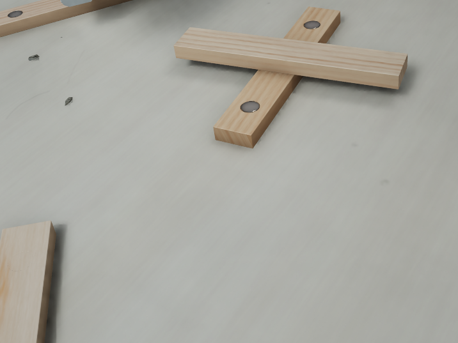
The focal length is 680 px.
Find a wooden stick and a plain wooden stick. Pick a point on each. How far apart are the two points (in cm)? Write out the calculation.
Wooden stick: pixel (38, 15), depth ≈ 37.9 cm
Plain wooden stick: pixel (369, 71), depth ≈ 28.7 cm
Difference in the image plane ≈ 17.1 cm
Depth difference = 37.9 − 28.7 = 9.2 cm
Total distance = √(difference in the image plane² + depth difference²) = √(17.1² + 9.2²) = 19.4 cm
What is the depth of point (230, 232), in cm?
24.1
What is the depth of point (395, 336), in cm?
20.1
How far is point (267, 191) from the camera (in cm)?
25.6
